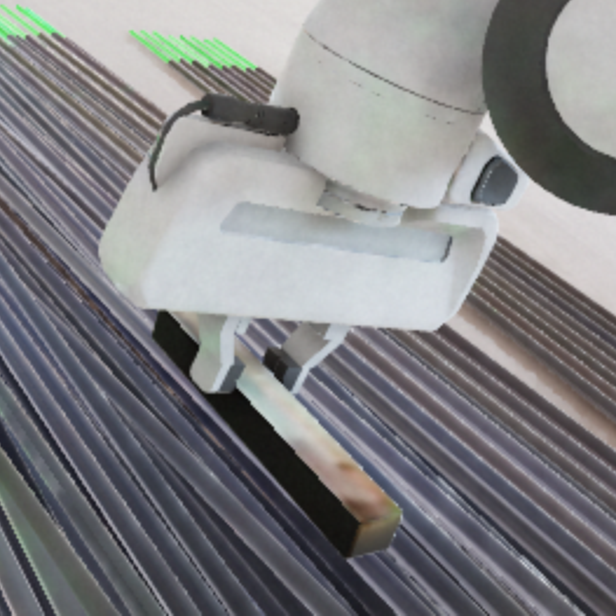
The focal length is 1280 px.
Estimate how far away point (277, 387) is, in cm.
60.1
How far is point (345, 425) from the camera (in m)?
0.67
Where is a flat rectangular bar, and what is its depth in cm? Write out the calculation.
Pixel: (282, 432)
Endpoints: (250, 449), (300, 405)
Apparent size = √((300 - 250)² + (449 - 405)²) = 67 px
Actual size ≈ 3.1 cm
Depth = focal length · actual size / apparent size = 1280 · 3.1 / 67 = 59.2 cm
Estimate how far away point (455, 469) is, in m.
0.70
